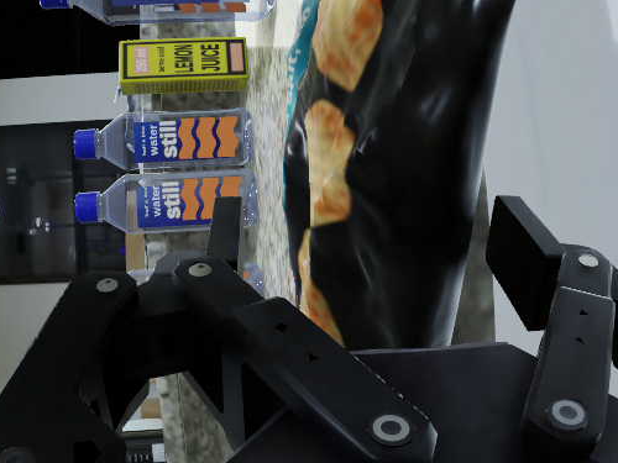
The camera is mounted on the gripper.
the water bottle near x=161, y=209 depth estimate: 22.5 inches
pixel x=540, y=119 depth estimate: 13.3 inches
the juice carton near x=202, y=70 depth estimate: 23.4 inches
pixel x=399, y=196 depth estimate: 5.1 inches
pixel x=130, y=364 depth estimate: 4.6 inches
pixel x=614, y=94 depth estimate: 10.6 inches
